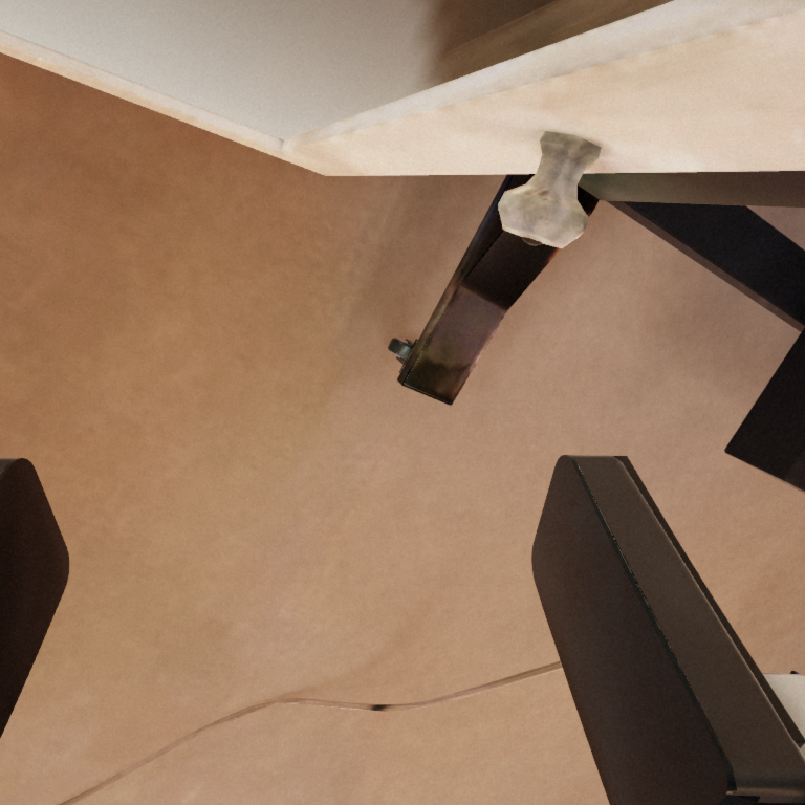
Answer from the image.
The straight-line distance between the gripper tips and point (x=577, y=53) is 110mm.
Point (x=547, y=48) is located 120mm from the end effector's fingertips.
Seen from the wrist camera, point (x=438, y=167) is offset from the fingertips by 56mm right.
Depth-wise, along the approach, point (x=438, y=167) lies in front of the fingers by 256mm.
